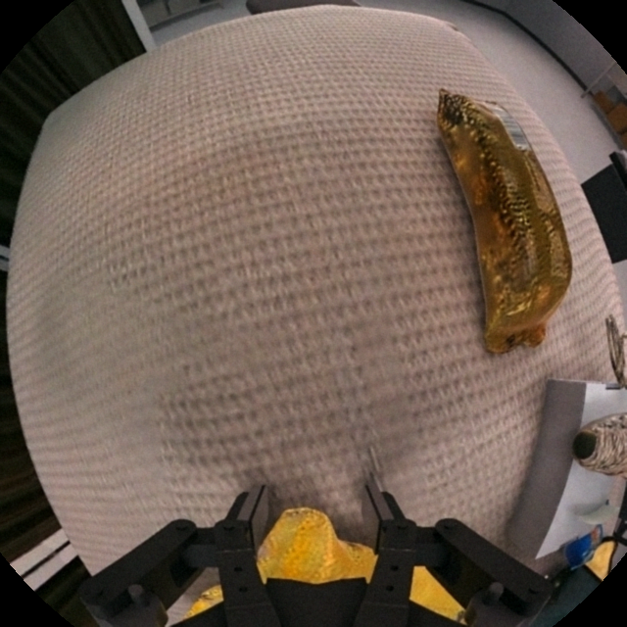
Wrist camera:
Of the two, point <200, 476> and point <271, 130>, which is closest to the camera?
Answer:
point <200, 476>
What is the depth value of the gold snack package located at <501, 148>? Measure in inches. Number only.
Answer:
4.1
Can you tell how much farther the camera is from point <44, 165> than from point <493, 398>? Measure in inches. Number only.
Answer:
0.9
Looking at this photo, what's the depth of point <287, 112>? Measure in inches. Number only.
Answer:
6.3
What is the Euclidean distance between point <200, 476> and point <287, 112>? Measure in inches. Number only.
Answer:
9.9
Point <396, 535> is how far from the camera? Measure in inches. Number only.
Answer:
2.9
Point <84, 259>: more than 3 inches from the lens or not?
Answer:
Yes.
